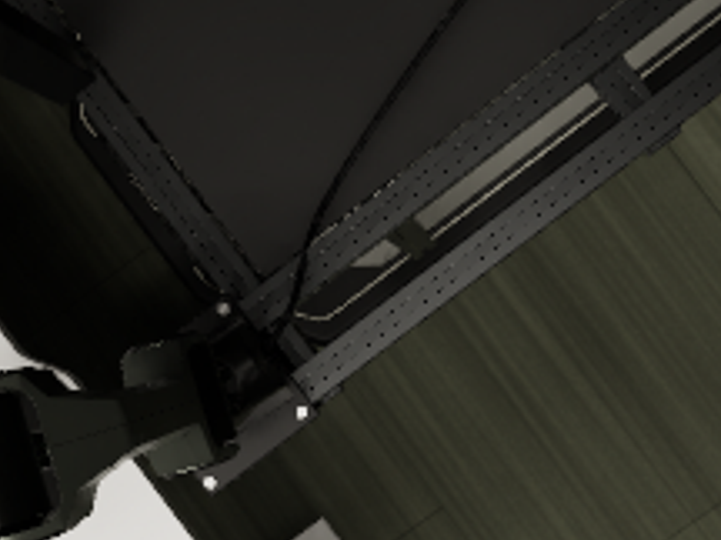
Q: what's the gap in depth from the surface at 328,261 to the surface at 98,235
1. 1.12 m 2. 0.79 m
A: 2
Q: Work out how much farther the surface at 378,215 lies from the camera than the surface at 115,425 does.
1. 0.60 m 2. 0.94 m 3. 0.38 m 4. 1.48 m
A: 3
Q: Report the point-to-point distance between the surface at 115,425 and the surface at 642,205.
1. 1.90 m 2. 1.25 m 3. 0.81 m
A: 2
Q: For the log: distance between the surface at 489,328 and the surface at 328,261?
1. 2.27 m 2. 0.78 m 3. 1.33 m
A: 2
